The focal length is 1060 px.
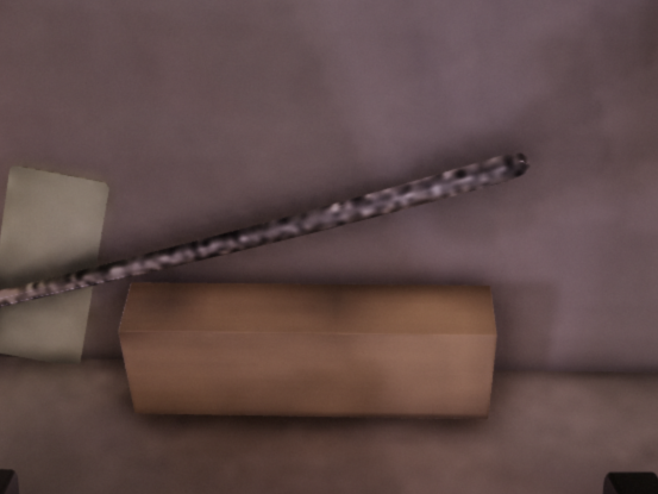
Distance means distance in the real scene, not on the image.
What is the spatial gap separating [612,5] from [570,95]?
19mm

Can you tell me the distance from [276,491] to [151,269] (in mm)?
52

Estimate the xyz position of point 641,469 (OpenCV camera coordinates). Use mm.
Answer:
(63, 45, 219)

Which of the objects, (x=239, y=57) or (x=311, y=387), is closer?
(x=239, y=57)

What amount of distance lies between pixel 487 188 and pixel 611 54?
0.116 ft

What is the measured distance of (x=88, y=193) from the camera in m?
0.206

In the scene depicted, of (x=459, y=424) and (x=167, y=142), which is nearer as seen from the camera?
(x=167, y=142)

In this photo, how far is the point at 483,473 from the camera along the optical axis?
0.719 feet

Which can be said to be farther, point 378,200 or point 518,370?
point 518,370

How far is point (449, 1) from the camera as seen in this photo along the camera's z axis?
17.8 centimetres

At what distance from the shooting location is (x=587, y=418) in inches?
8.96

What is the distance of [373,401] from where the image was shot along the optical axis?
22.3 centimetres

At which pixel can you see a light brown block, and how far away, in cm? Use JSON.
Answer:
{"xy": [230, 363], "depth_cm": 21.7}

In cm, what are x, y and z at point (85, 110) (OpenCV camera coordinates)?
(-4.6, -2.6, 19.5)

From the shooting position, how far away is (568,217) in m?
0.208

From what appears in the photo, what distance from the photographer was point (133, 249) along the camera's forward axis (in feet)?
0.712

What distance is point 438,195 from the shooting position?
0.200 meters

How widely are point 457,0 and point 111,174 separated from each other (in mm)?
75
